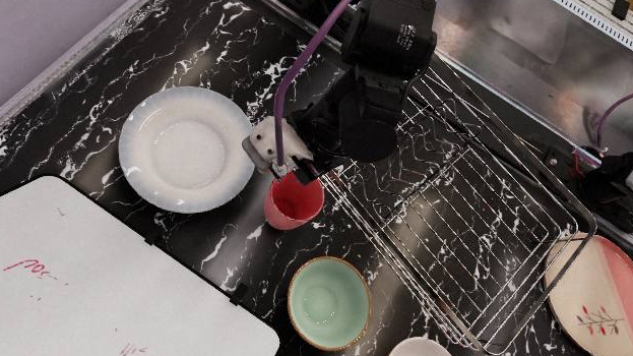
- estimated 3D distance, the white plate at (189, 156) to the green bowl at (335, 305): 12.6in
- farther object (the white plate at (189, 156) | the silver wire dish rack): the white plate
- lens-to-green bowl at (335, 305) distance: 27.5in
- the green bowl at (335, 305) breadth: 4.8in
